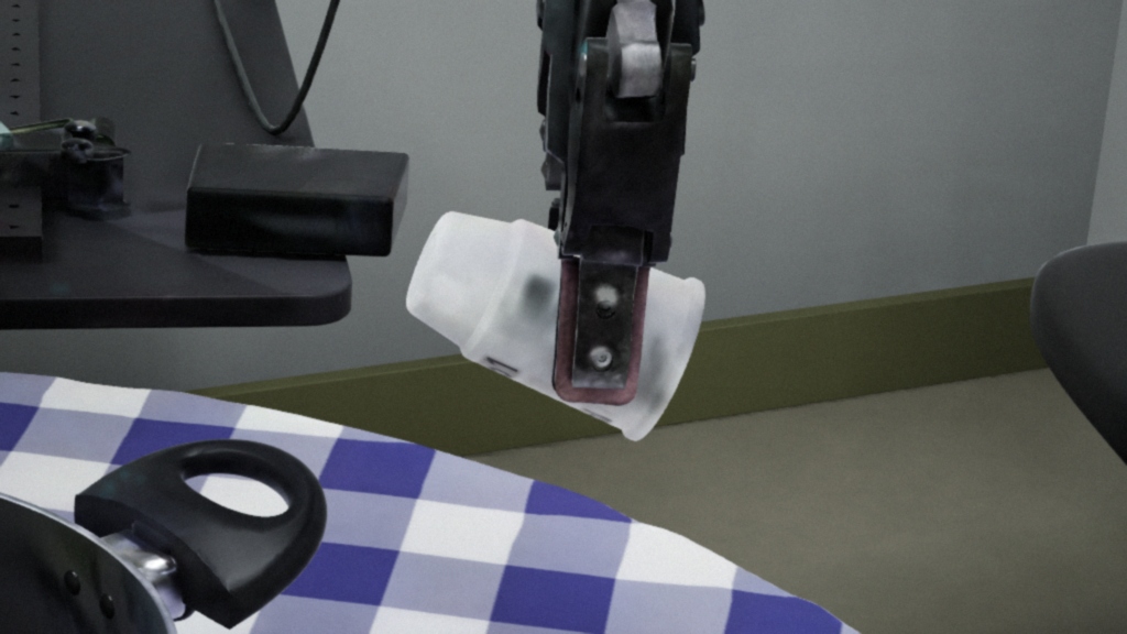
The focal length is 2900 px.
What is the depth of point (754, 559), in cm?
269.0
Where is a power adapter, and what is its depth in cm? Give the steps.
Position in the image: (270, 207)
Edges: (186, 194), (406, 205)
Apparent span = sqrt((406 - 186)^2 + (205 - 194)^2) = 220 px
True span: about 10.2 cm
Depth = focal length * true span / apparent span = 2900 * 10.2 / 220 = 134.5 cm
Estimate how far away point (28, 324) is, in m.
1.255
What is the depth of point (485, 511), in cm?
110.8
